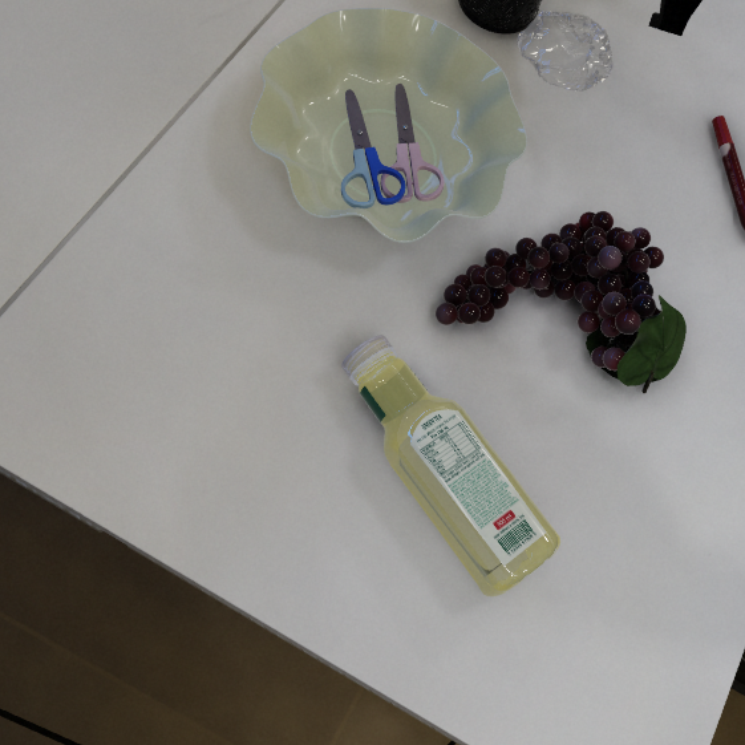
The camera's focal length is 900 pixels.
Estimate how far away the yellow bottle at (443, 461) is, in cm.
63.0
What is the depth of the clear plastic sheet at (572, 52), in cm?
83.1
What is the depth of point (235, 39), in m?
0.784
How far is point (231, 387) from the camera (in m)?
0.668
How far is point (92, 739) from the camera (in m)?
1.210
